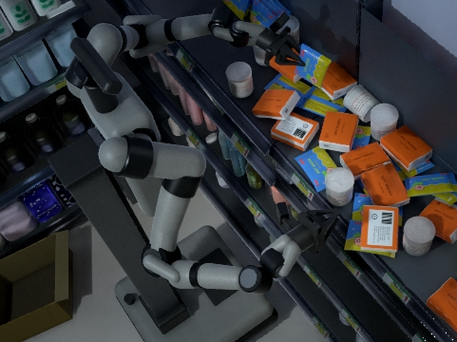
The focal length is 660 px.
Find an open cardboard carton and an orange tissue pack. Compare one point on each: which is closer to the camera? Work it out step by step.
Open cardboard carton: pixel (14, 313), depth ≈ 278.8 cm
Orange tissue pack: pixel (359, 156), depth ≈ 178.1 cm
Compare the depths: 178.1 < 278.8
Closer: orange tissue pack
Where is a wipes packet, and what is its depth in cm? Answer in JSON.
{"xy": [353, 224], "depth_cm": 171.6}
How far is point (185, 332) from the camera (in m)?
2.464
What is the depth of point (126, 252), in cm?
196.5
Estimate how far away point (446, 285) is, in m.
1.585
